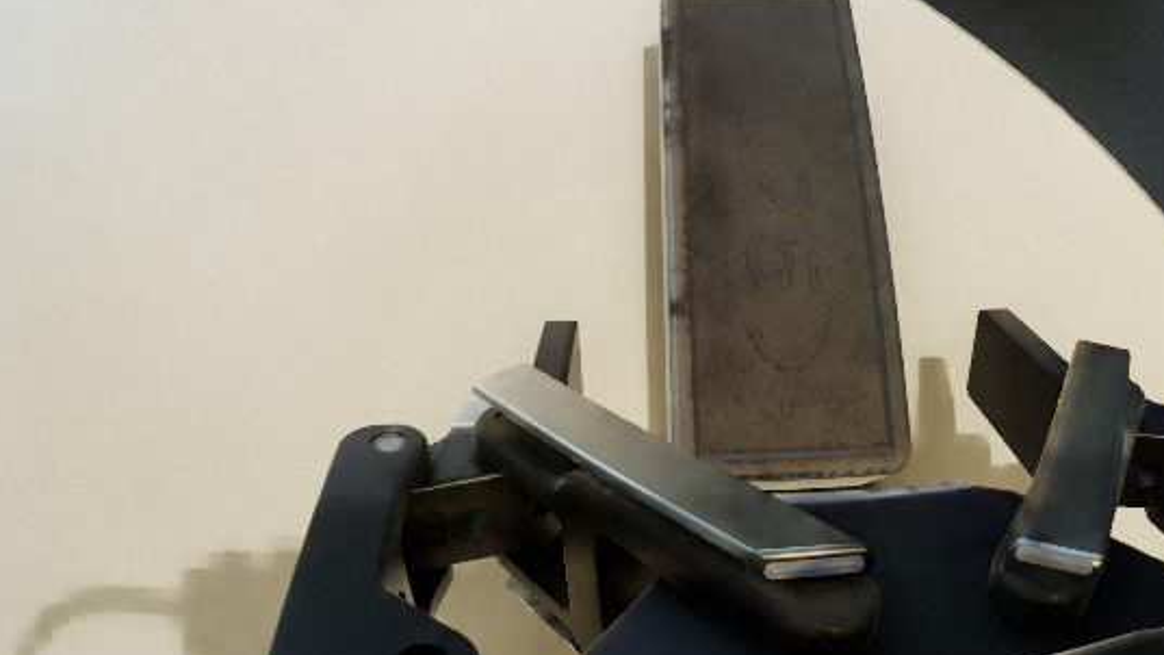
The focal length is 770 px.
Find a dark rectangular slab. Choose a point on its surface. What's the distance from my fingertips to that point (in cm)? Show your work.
Where the fingertips would meet: at (774, 333), depth ≈ 17.3 cm
Dark rectangular slab: at (753, 105), depth ≈ 17.7 cm
Ahead = object depth - fingertip depth = 17.7 - 17.3 = 0.4 cm
Right of the fingertips ≈ -0.4 cm
Down from the fingertips ≈ -5.3 cm
Total distance = √(ahead² + right² + down²) = √(0.4² + (-0.4)² + (-5.3)²) = 5.3 cm
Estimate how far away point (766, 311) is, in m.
0.160
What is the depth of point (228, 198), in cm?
19.4
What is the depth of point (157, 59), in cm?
21.0
